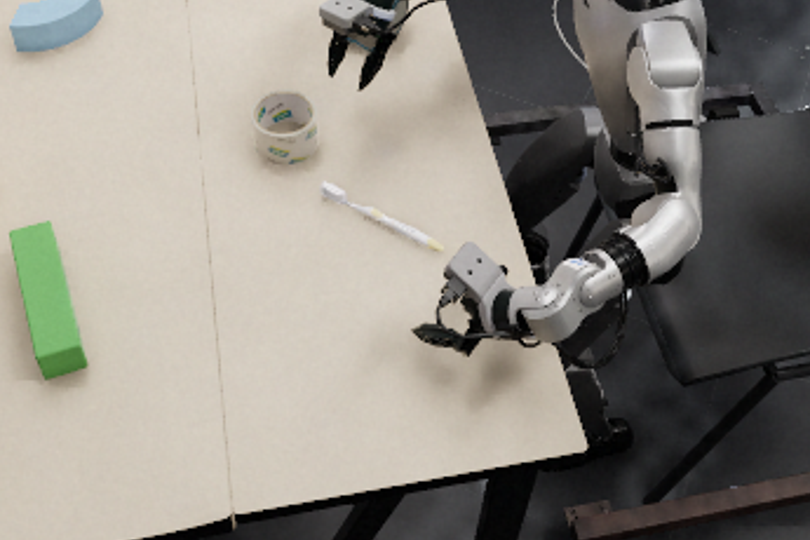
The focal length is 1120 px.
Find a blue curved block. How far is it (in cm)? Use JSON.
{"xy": [66, 24], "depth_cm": 161.6}
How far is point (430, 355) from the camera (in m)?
1.337
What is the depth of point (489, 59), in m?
2.837
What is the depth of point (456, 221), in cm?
147.4
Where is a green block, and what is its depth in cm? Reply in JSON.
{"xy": [50, 346], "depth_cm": 125.1}
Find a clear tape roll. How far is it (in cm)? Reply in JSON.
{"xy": [308, 144], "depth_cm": 151.1}
